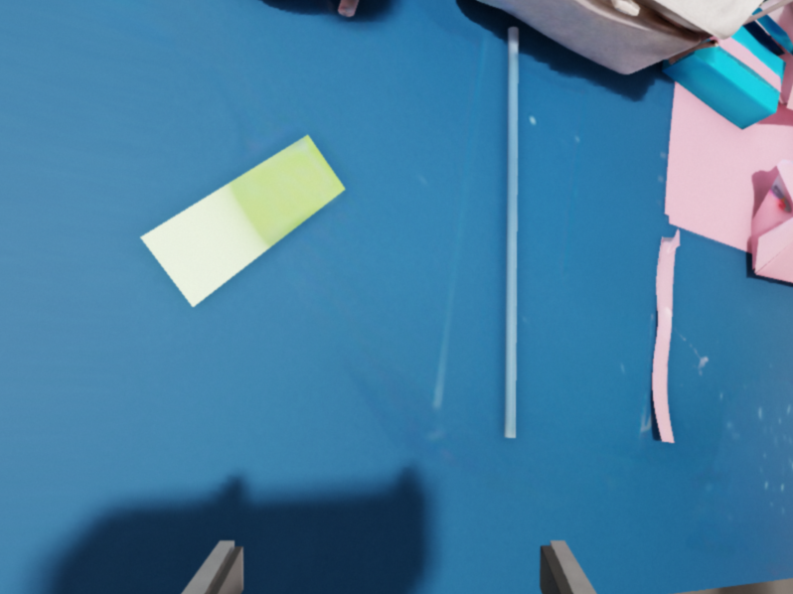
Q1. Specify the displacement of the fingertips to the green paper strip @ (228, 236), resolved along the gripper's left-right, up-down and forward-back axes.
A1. Left by 3.5 in, up by 3.5 in, forward by 6.1 in

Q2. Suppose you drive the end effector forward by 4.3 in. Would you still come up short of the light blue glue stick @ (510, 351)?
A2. Yes

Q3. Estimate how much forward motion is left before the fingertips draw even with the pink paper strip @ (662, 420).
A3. 10.8 in

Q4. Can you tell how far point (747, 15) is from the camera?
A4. 14.5 in

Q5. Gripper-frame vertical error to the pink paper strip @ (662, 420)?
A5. Down by 1.8 in

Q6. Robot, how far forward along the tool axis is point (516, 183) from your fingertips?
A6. 9.7 in

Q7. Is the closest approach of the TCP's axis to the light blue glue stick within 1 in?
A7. No

